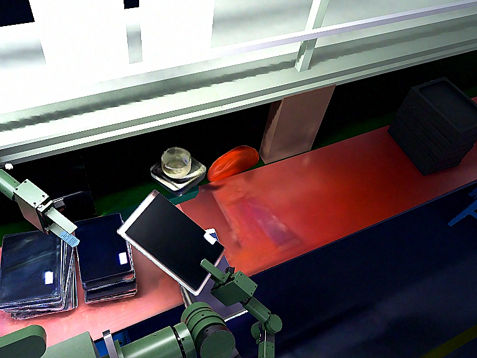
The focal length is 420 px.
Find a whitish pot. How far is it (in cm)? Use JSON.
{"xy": [172, 165], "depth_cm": 171.5}
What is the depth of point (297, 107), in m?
1.63
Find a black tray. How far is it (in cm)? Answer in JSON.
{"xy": [404, 130], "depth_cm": 194.3}
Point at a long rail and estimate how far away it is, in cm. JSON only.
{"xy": [151, 113], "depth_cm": 135.0}
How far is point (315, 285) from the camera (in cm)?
225.7
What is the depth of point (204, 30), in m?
1.22
